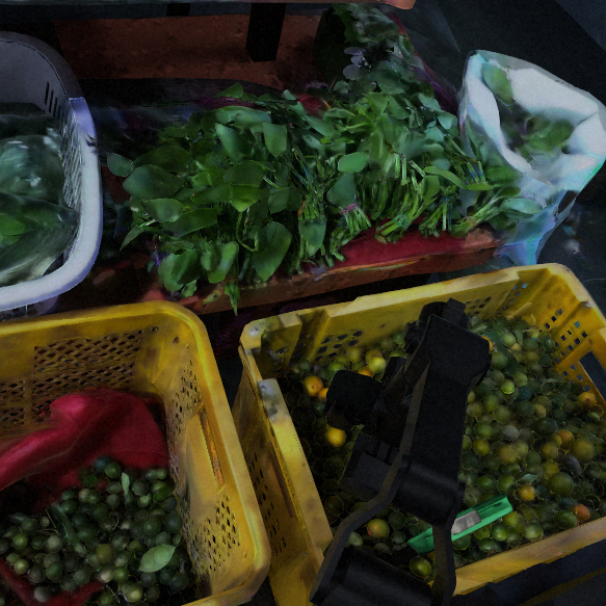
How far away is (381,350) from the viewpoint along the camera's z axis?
936 mm

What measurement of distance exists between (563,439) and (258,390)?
41.7 centimetres

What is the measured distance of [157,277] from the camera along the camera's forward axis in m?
0.807

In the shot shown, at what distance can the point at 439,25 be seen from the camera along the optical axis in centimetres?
185.0

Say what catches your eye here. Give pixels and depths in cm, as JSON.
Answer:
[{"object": "yellow crate", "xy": [167, 350], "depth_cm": 83.4}]

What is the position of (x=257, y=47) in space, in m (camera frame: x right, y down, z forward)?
(-0.079, -0.440, 1.076)

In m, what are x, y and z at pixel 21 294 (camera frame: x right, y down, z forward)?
(-0.280, -0.008, 0.623)

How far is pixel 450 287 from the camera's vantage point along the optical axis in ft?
2.939

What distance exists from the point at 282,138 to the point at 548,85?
582 millimetres

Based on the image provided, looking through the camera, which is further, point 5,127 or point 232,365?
point 232,365

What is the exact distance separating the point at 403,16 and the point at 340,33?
0.899m

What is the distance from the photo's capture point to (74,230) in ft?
2.255

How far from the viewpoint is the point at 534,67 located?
42.76 inches

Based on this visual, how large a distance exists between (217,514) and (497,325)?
1.650ft

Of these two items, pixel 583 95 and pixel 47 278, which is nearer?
pixel 47 278

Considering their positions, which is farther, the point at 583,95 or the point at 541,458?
the point at 583,95

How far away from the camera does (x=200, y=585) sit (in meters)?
0.826

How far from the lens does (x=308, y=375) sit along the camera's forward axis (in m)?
0.892
